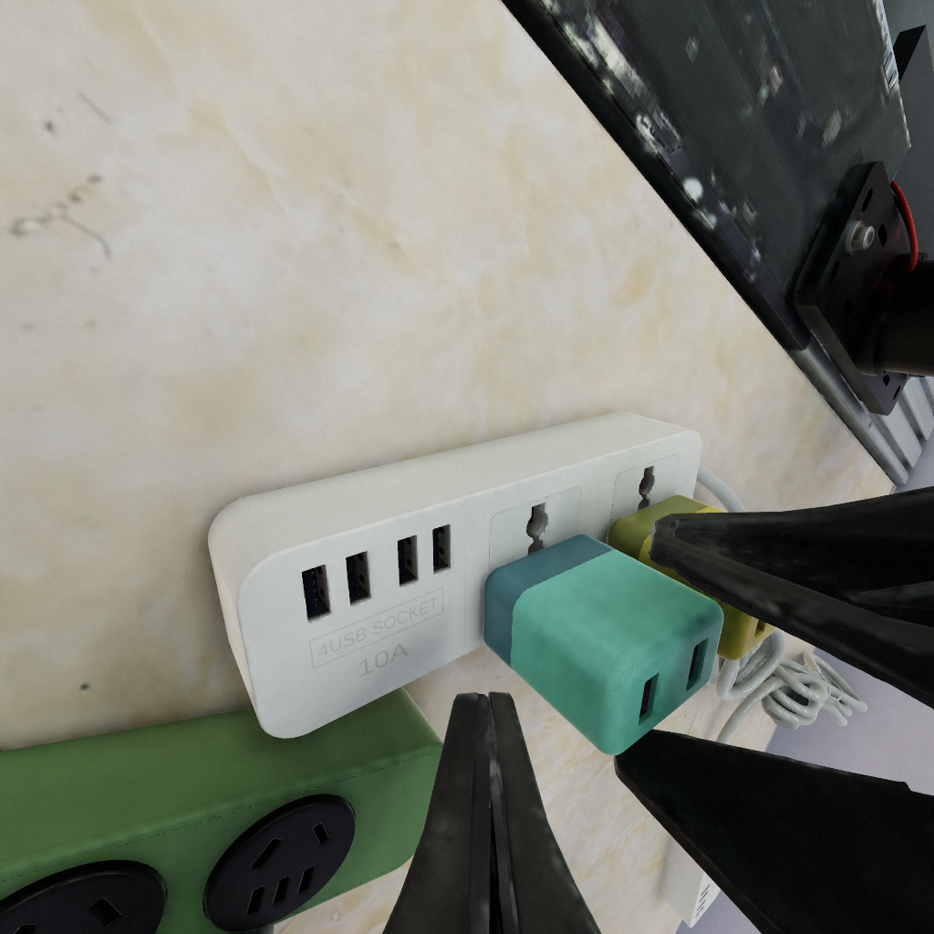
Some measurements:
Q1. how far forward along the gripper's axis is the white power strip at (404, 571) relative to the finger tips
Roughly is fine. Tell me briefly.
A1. 0.03 metres from the fingertips.

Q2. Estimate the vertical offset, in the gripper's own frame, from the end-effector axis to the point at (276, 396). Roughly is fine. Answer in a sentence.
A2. The TCP, moving up or down in the gripper's own frame to center on the point at (276, 396), needs to go 0.06 metres up.

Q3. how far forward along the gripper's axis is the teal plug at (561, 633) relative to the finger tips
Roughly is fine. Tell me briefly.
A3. 0.02 metres from the fingertips.

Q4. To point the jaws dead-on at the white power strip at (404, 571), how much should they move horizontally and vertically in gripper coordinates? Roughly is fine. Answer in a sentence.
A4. The in-plane displacement from the gripper axis to the white power strip at (404, 571) amounts to 0.02 metres to the left and 0.02 metres up.

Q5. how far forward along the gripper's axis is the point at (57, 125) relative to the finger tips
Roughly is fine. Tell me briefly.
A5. 0.03 metres from the fingertips.

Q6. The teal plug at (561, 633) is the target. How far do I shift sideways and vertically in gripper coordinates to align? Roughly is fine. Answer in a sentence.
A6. You'd move 0.02 metres to the right and 0.01 metres up.

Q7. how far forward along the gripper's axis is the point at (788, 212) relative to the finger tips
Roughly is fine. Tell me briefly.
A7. 0.18 metres from the fingertips.

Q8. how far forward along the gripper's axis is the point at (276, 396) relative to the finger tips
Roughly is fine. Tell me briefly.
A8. 0.05 metres from the fingertips.

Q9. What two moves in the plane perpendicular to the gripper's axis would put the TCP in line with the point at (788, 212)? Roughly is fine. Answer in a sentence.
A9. To center the point at (788, 212) on the tool axis, the gripper moves 0.14 metres to the right and 0.11 metres up.

